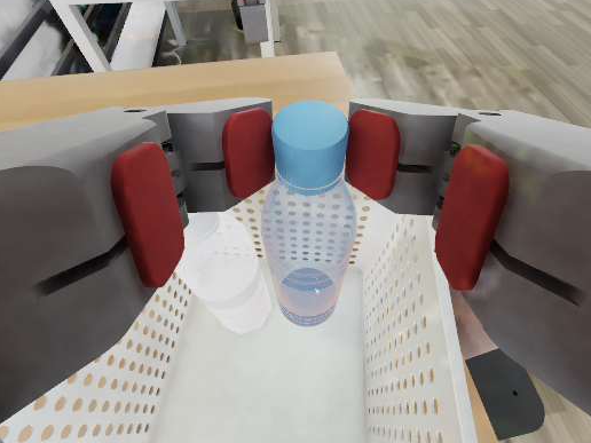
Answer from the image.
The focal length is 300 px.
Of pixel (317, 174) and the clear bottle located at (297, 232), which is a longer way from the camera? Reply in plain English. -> Between pixel (317, 174) and the clear bottle located at (297, 232), the one lying at greater depth is the clear bottle located at (297, 232).
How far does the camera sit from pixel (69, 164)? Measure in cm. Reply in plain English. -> The depth at pixel (69, 164) is 5cm.
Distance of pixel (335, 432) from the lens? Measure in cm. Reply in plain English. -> Judging by eye, pixel (335, 432) is 30cm from the camera.
